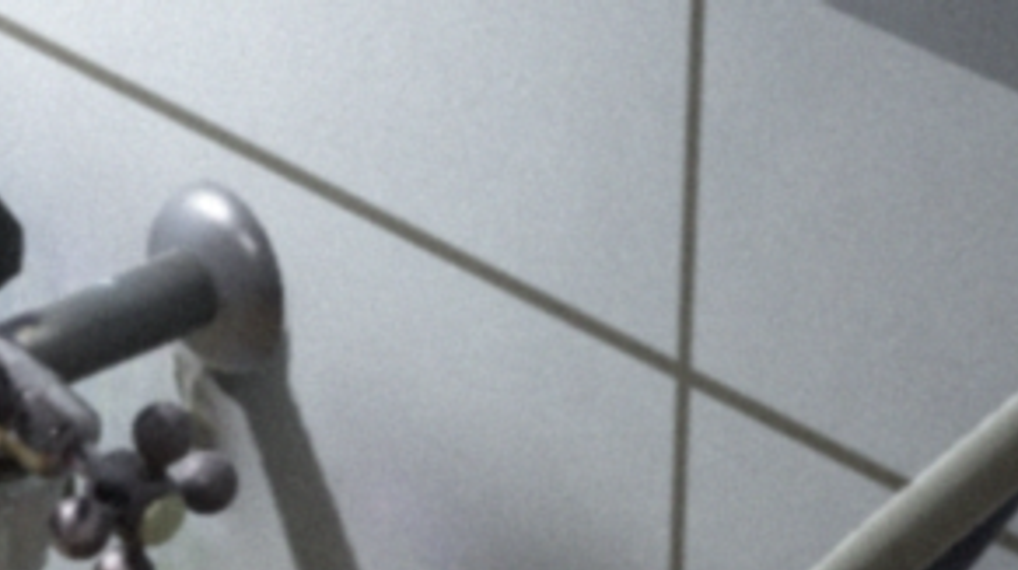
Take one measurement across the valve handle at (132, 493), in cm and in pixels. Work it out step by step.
Real size ≈ 2.6 cm
Opposite edges: (96, 461), (174, 531)
Size in the image = sqrt((174 - 96)^2 + (531 - 461)^2) = 105 px
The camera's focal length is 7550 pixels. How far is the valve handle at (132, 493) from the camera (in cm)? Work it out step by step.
Depth = focal length * real size / size in the image = 7550 * 2.6 / 105 = 187.0 cm
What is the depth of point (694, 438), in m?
1.805
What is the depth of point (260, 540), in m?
1.959
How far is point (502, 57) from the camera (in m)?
1.818
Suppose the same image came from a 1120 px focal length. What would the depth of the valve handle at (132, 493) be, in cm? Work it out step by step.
Depth = focal length * real size / size in the image = 1120 * 2.6 / 105 = 27.7 cm
